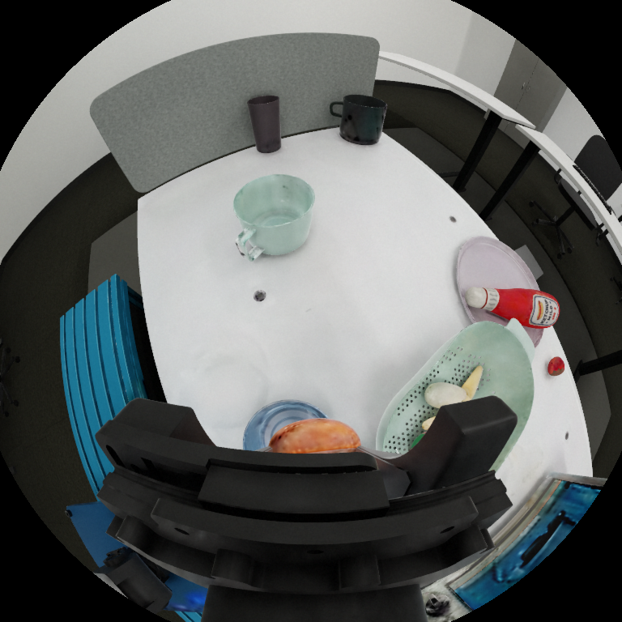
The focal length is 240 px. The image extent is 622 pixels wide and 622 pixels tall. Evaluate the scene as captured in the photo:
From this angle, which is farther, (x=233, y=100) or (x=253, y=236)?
(x=233, y=100)

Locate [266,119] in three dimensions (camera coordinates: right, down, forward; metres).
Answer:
(-0.105, -0.448, 0.415)

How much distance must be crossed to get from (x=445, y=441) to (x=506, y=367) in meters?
0.351

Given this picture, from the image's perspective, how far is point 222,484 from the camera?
2.8 cm

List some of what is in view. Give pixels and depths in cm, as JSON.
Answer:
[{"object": "green mug", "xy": [277, 221], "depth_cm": 41.6}, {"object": "big black cup", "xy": [356, 119], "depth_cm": 46.4}, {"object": "tall dark cup", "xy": [270, 126], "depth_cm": 43.7}]

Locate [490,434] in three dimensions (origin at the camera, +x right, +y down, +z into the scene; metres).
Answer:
(0.041, 0.028, 0.037)

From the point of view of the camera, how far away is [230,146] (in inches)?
19.92

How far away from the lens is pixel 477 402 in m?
0.044

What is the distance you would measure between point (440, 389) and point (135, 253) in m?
1.541

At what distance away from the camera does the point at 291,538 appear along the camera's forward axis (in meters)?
0.020

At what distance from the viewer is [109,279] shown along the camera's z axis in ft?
3.422

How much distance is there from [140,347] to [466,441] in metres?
0.530

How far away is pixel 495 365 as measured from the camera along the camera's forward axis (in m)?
0.281

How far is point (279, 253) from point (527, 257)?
165.6 cm

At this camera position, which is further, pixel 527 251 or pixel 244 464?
pixel 527 251

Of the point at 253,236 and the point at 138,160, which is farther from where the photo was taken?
the point at 138,160

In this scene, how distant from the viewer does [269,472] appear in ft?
0.105

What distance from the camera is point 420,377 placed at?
0.753ft
